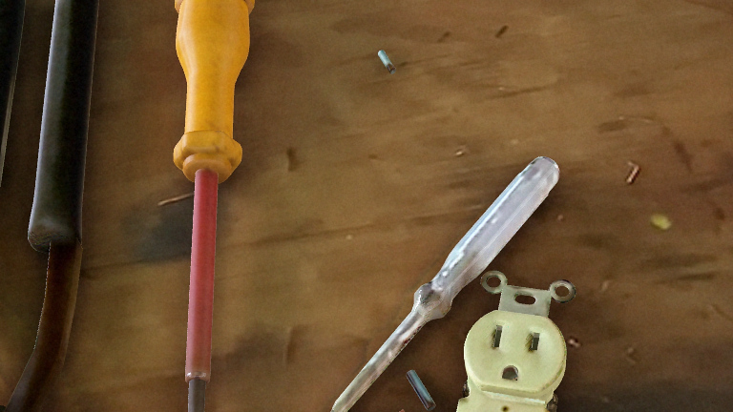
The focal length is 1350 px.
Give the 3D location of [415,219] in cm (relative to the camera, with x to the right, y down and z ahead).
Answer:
(1.8, 0.5, 50.6)

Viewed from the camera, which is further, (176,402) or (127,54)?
(127,54)

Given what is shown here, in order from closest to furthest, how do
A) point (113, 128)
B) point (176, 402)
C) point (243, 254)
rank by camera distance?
point (176, 402), point (243, 254), point (113, 128)

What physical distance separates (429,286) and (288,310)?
53mm

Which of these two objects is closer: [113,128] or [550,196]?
[550,196]

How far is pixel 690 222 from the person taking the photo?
1.626 feet

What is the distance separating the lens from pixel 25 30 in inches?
22.66

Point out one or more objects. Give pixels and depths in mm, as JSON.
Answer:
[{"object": "black handled pliers", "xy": [60, 218], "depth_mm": 498}, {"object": "short grey-teal cylinder", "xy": [425, 400], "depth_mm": 460}, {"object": "clear screwdriver", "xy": [523, 185], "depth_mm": 495}, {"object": "cream double outlet", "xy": [520, 343], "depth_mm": 454}]

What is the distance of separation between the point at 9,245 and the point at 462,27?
0.661ft

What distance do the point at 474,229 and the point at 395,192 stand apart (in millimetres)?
41

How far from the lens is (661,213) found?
19.65 inches

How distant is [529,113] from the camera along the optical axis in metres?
0.530

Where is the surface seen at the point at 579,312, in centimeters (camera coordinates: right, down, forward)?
(7.6, 3.8, 47.9)

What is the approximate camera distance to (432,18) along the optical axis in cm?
56.1

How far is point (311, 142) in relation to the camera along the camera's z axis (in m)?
0.530

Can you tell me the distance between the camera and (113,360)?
19.00 inches

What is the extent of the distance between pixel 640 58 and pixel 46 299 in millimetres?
249

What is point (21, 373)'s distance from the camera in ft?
1.584
